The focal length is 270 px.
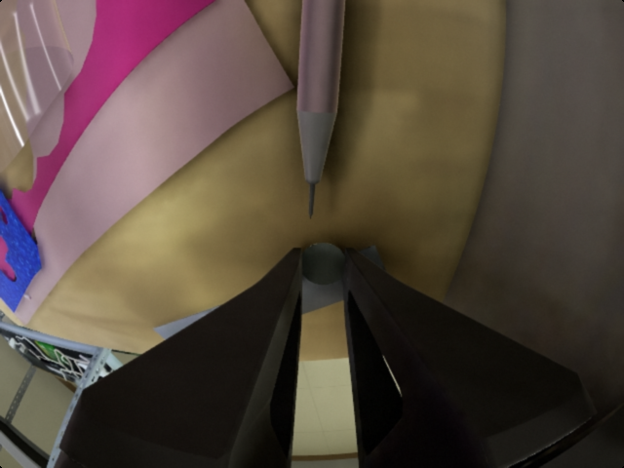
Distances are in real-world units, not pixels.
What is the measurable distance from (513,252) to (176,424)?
84 millimetres

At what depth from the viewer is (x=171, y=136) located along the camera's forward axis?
0.219ft

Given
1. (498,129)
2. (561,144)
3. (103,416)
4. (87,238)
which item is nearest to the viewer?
(103,416)

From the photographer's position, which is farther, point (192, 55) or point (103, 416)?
point (192, 55)

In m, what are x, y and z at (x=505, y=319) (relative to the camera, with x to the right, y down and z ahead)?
(0.058, 0.026, 0.063)

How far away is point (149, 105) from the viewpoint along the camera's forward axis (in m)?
0.061

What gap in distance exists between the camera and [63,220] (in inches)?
3.15

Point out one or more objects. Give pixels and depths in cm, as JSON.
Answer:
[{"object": "magenta card sheet", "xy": [121, 40], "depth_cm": 4.8}, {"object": "blue glitter sheet", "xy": [21, 250], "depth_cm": 8.5}, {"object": "pale pink card sheet", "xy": [134, 151], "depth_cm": 6.8}]

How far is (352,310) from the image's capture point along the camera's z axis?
0.077 m

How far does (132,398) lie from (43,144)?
108mm

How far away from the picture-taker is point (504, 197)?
0.066 metres

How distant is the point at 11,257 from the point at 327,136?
0.195 metres

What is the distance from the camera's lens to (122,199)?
7.7cm

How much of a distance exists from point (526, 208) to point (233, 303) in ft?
0.247

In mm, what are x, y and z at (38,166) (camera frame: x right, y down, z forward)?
(-111, -28, 65)

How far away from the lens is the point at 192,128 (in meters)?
0.066

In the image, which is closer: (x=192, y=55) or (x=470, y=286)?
(x=192, y=55)

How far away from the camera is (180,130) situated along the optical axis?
66 millimetres
